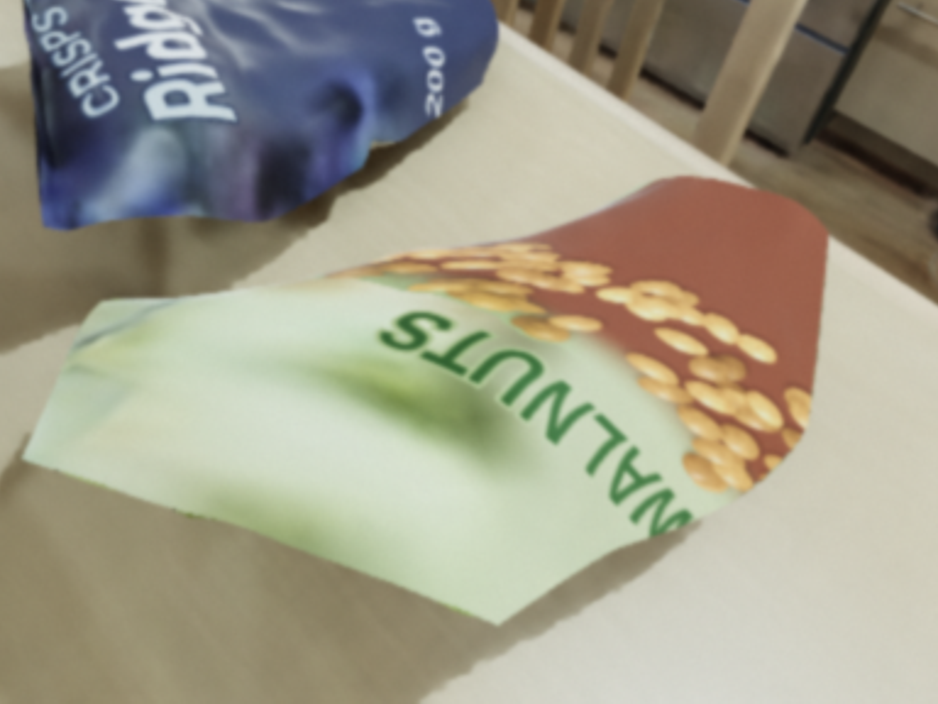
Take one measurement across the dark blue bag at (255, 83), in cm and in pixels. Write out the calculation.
Real size ≈ 24.6 cm
Endpoints: (32, 83), (481, 83)
Size in the image = 481 − 32 = 449 px
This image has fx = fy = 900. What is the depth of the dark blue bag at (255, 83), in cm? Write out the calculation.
Depth = focal length × real size / size in the image = 900 × 24.6 / 449 = 49.3 cm
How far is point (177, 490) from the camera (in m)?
0.24
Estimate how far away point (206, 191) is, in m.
0.40
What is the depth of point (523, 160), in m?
0.54
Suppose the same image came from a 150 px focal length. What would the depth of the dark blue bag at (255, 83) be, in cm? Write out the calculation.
Depth = focal length × real size / size in the image = 150 × 24.6 / 449 = 8.2 cm
